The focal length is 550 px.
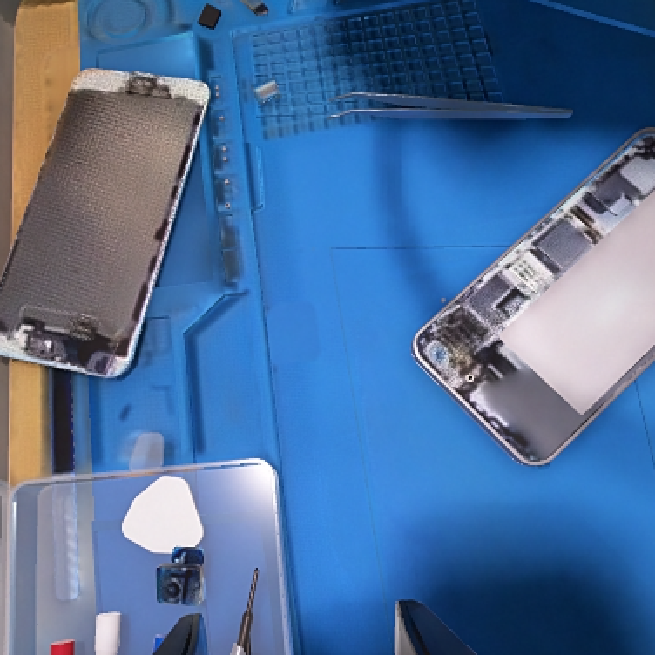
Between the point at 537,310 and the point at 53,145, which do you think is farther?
the point at 53,145

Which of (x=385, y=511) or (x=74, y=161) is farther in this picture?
(x=74, y=161)

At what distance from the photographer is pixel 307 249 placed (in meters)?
0.26

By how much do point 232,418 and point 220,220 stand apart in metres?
0.09

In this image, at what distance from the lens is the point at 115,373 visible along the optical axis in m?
0.23

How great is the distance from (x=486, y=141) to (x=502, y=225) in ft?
0.14

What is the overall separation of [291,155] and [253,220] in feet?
0.12

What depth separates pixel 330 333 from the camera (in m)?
0.24

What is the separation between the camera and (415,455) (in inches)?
8.98

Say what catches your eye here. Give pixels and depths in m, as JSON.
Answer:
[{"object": "detached phone screen", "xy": [126, 187], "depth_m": 0.256}, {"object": "steel tweezers", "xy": [507, 110], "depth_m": 0.264}]

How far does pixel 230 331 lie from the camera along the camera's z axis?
24.4 centimetres

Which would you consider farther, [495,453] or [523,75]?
[523,75]

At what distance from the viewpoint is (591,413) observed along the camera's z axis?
227 mm

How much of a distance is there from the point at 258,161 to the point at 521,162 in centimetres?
12.2

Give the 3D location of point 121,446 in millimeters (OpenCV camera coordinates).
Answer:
(-89, 51, 230)

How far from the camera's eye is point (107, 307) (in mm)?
240

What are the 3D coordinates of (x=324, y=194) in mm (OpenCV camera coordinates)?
(-2, -62, 262)

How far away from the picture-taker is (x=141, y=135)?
10.40 inches
